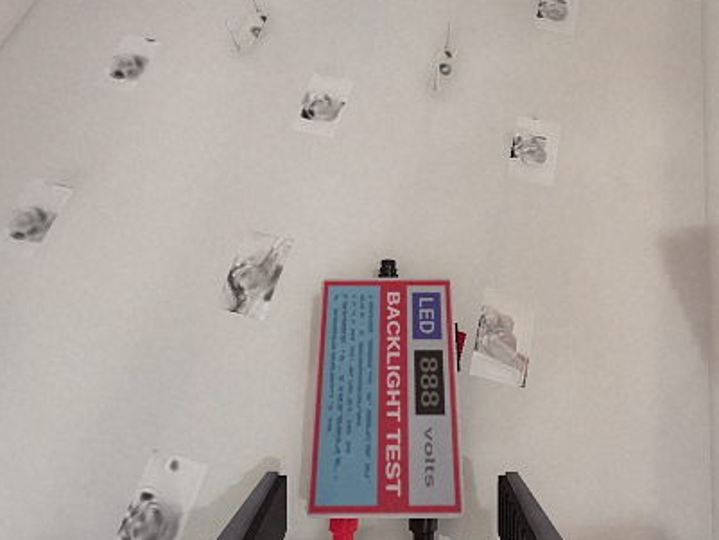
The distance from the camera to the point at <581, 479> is 0.167 m.
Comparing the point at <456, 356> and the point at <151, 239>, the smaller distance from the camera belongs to the point at <456, 356>.
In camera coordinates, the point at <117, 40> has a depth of 0.279 m.
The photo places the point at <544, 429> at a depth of 0.176 m.
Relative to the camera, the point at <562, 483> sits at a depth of 0.168 m.
